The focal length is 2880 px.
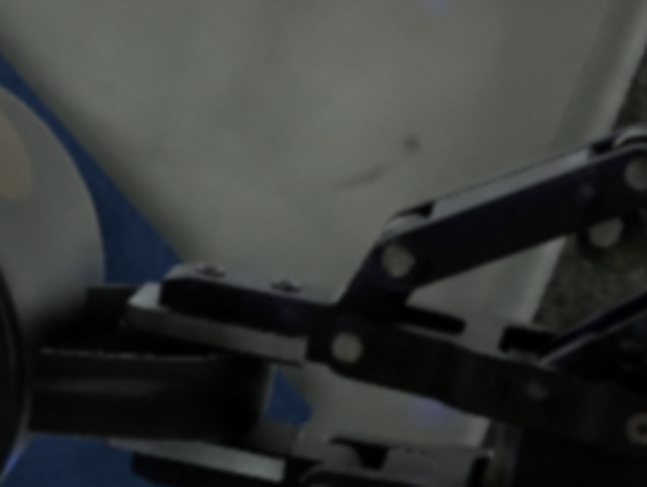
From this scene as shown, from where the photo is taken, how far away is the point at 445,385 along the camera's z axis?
0.54m

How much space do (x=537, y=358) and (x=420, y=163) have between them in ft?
0.30

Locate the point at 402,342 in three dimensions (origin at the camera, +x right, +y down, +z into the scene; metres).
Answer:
(0.015, 0.019, 0.542)

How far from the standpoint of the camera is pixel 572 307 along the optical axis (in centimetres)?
154.9

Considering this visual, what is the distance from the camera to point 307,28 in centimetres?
64.4

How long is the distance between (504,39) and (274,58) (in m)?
0.05

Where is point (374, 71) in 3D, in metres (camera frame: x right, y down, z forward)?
(0.011, -0.038, 0.644)

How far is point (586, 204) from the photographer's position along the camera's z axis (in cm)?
53.3

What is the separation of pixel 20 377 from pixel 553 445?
0.336 ft

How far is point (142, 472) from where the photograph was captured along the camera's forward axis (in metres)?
0.56

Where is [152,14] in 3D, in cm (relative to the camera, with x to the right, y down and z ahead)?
(-3.8, -5.1, 64.2)

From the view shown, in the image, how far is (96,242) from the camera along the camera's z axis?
0.59 metres

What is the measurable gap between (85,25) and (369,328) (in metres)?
0.13

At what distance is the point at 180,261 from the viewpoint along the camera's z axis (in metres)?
0.63

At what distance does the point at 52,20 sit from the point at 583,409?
0.17m

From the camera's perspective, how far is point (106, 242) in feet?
2.06

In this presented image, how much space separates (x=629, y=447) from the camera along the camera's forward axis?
1.749 ft

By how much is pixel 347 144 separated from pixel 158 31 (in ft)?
0.16
